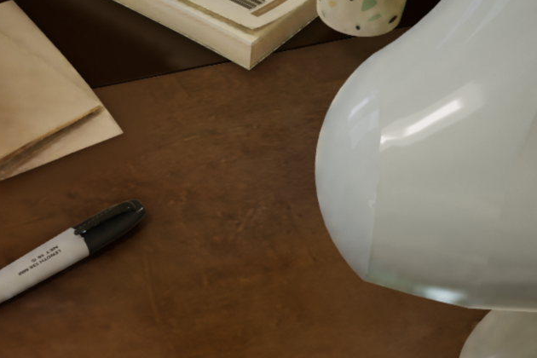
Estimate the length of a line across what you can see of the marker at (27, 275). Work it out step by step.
Real span ≈ 2.0 cm
Edge pixels: (18, 259), (33, 285)
Span in pixels = √((33 − 18)² + (285 − 259)²) = 30 px
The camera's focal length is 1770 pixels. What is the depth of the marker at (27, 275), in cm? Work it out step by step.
Depth = focal length × real span / span in pixels = 1770 × 2.0 / 30 = 118.0 cm
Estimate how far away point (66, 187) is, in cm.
119.2
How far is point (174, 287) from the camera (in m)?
1.15
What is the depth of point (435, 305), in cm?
115.2
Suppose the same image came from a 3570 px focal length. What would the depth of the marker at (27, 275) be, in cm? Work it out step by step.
Depth = focal length × real span / span in pixels = 3570 × 2.0 / 30 = 238.0 cm
